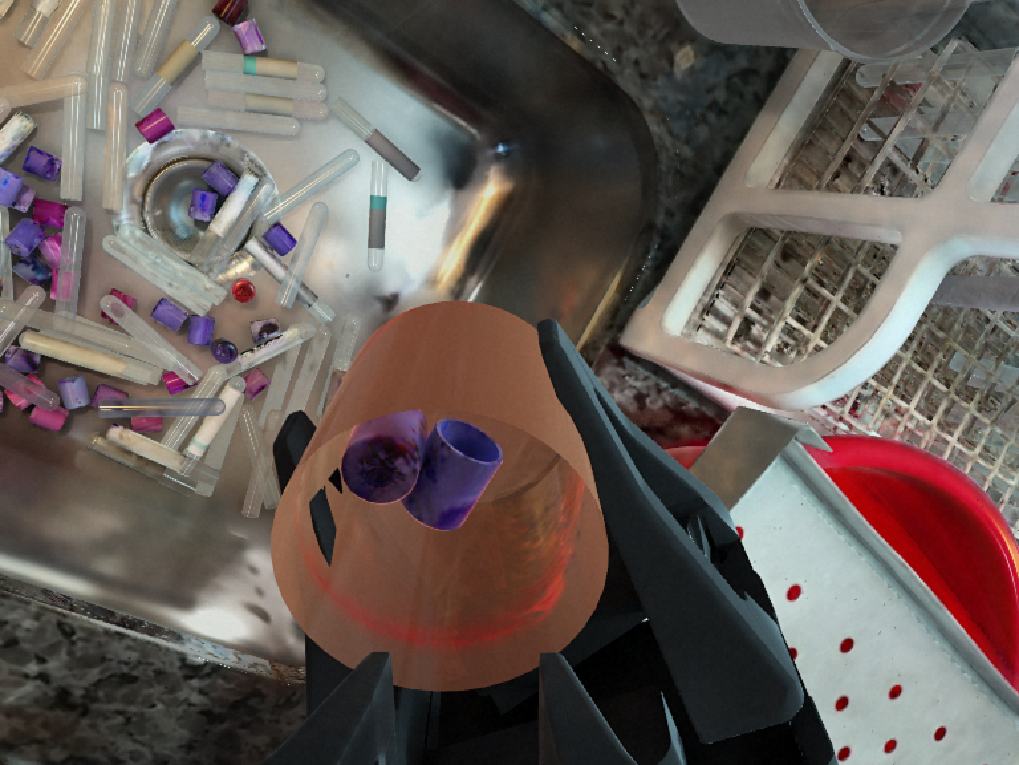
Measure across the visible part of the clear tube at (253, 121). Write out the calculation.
Actual size ~ 7.7 cm
Edges: (176, 113), (299, 127)
Apparent size = sqrt((299 - 176)**2 + (127 - 113)**2) = 124 px
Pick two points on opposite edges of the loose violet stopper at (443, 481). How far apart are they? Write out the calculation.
Actual size ~ 2.4 cm
Edges: (419, 521), (478, 427)
Apparent size = sqrt((478 - 419)**2 + (521 - 427)**2) = 111 px
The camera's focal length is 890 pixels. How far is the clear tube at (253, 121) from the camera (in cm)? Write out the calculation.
Depth = focal length * actual size / apparent size = 890 * 7.7 / 124 = 55.3 cm
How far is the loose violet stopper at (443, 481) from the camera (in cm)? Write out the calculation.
Depth = focal length * actual size / apparent size = 890 * 2.4 / 111 = 19.2 cm
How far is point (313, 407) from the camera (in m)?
0.655
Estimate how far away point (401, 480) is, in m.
0.178
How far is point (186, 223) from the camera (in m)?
0.612
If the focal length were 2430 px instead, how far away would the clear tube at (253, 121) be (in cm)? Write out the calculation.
Depth = focal length * actual size / apparent size = 2430 * 7.7 / 124 = 150.9 cm
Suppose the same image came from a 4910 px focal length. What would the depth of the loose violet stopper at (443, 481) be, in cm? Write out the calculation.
Depth = focal length * actual size / apparent size = 4910 * 2.4 / 111 = 106.2 cm
